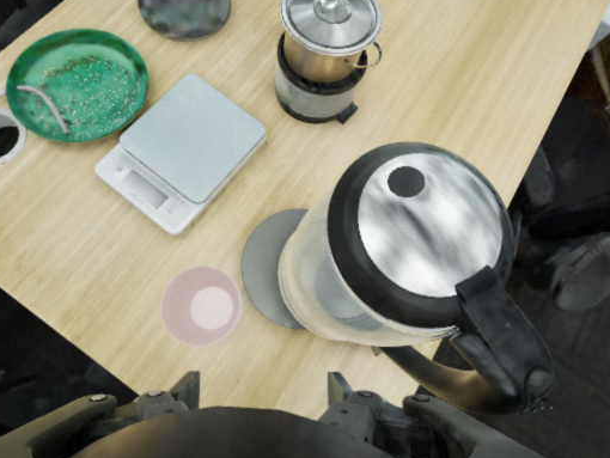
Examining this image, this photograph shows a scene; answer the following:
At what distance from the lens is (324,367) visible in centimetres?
37.9

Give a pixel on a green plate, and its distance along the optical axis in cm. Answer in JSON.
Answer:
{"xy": [96, 97], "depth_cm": 42.6}

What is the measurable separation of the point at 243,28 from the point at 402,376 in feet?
1.90

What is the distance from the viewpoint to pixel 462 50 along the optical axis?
57.0 cm

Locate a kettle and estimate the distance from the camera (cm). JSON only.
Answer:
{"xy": [413, 256], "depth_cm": 18.2}

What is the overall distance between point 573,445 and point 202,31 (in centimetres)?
169.6

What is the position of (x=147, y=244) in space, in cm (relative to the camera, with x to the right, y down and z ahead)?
(-21.1, 2.1, 38.2)

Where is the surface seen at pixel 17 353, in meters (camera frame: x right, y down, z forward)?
(-0.970, 0.419, 0.906)

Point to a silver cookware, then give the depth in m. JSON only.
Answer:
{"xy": [328, 13], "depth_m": 0.369}

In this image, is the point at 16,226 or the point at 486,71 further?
the point at 486,71

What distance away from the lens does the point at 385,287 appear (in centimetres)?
18.0

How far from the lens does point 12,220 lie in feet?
1.18

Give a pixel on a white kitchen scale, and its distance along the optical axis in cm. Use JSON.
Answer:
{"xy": [180, 175], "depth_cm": 39.1}

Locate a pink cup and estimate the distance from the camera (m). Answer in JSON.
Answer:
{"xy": [211, 300], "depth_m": 0.357}

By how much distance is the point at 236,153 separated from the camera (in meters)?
0.41

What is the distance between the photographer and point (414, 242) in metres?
0.18

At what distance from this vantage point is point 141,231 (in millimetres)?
386

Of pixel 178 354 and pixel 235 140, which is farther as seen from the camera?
pixel 235 140

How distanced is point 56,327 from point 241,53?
0.47 meters

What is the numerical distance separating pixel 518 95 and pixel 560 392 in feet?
3.95

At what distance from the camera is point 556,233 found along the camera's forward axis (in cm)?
72.0

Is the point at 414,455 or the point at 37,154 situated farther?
the point at 37,154
